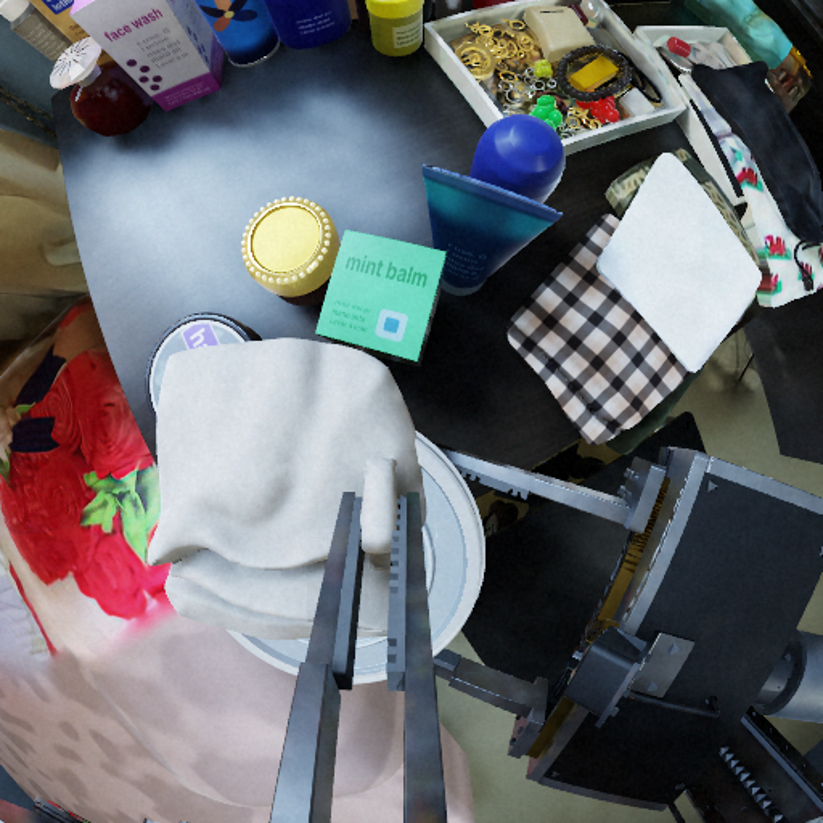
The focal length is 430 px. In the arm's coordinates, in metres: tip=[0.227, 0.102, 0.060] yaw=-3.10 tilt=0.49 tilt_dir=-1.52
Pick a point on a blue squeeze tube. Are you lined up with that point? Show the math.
Blue squeeze tube: at (492, 214)
Spot straight below the gripper: (386, 491)
Offset right in the image ≈ 0.040 m
Offset up in the image ≈ 0.104 m
Image right, in the arm's axes = (cos(yaw), sin(yaw)) = (cos(-3.10), sin(-3.10)) = (-0.999, -0.042)
Image up, in the arm's axes = (-sin(yaw), cos(yaw)) = (0.042, -0.999)
Move = offset right × image right + offset up × image up = 0.040 × (-0.999, -0.042) + 0.104 × (0.042, -0.999) = (-0.036, -0.106) m
Goal = tip + move = (0.227, 0.102) + (-0.036, -0.106) = (0.191, -0.004) m
Distance to move = √((-0.036)² + (-0.106)²) = 0.112 m
Lined up (within 0.02 m)? 0.112 ≥ 0.02, so no
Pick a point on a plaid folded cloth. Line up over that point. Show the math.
Plaid folded cloth: at (576, 362)
Spot straight below the gripper: (386, 491)
Offset right in the image ≈ 0.108 m
Offset up in the image ≈ 0.052 m
Image right, in the arm's axes = (cos(yaw), sin(yaw)) = (cos(-3.10), sin(-3.10)) = (-0.999, -0.042)
Image up, in the arm's axes = (-sin(yaw), cos(yaw)) = (0.042, -0.999)
Move = offset right × image right + offset up × image up = 0.108 × (-0.999, -0.042) + 0.052 × (0.042, -0.999) = (-0.106, -0.056) m
Goal = tip + move = (0.227, 0.102) + (-0.106, -0.056) = (0.121, 0.046) m
Distance to move = √((-0.106)² + (-0.056)²) = 0.120 m
Lined up to begin with (within 0.02 m)? 0.120 ≥ 0.02, so no
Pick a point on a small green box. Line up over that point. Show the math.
Small green box: at (362, 290)
Spot straight below the gripper: (386, 491)
Offset right in the image ≈ -0.013 m
Offset up in the image ≈ 0.078 m
Image right, in the arm's axes = (cos(yaw), sin(yaw)) = (cos(-3.10), sin(-3.10)) = (-0.999, -0.042)
Image up, in the arm's axes = (-sin(yaw), cos(yaw)) = (0.042, -0.999)
Move = offset right × image right + offset up × image up = -0.013 × (-0.999, -0.042) + 0.078 × (0.042, -0.999) = (0.016, -0.077) m
Goal = tip + move = (0.227, 0.102) + (0.016, -0.077) = (0.243, 0.025) m
Distance to move = √(0.016² + (-0.077)²) = 0.079 m
Lined up to begin with (within 0.02 m)? 0.079 ≥ 0.02, so no
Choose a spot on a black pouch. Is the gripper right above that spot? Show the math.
Black pouch: at (756, 116)
Spot straight below the gripper: (386, 491)
Offset right in the image ≈ 0.272 m
Offset up in the image ≈ 0.250 m
Image right, in the arm's axes = (cos(yaw), sin(yaw)) = (cos(-3.10), sin(-3.10)) = (-0.999, -0.042)
Image up, in the arm's axes = (-sin(yaw), cos(yaw)) = (0.042, -0.999)
Move = offset right × image right + offset up × image up = 0.272 × (-0.999, -0.042) + 0.250 × (0.042, -0.999) = (-0.261, -0.261) m
Goal = tip + move = (0.227, 0.102) + (-0.261, -0.261) = (-0.034, -0.159) m
Distance to move = √((-0.261)² + (-0.261)²) = 0.369 m
Lined up (within 0.02 m)? 0.369 ≥ 0.02, so no
